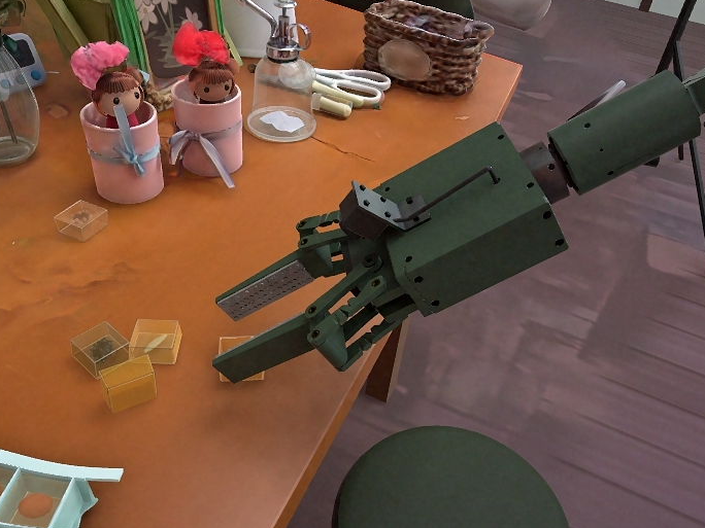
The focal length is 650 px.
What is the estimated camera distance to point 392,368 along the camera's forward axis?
1308 mm

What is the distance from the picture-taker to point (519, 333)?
1.580 m

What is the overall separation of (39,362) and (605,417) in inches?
49.39

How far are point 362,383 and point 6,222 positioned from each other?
13.25 inches

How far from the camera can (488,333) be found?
1.569 m

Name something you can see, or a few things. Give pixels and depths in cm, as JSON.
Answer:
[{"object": "brown wicker basket", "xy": [392, 37], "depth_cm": 83.1}, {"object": "transparent block", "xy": [164, 341], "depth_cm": 45.2}, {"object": "clear spray bottle", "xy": [277, 101], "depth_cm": 69.0}, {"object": "pink pot", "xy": [118, 144], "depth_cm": 55.6}]

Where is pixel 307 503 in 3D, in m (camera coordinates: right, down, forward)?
(-0.081, 0.437, 1.181)

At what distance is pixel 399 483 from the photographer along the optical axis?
0.739 meters

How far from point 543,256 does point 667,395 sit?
4.260 feet

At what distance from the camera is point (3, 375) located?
43.6cm

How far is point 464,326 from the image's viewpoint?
1580 millimetres

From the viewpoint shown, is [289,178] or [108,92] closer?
[108,92]

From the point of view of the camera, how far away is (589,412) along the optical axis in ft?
4.625

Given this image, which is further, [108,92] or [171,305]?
[108,92]

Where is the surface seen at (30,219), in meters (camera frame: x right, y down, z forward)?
(-0.280, -0.039, 0.566)

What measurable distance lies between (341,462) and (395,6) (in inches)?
32.66

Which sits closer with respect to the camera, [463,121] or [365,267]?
[365,267]

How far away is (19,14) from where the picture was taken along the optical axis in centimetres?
57.6
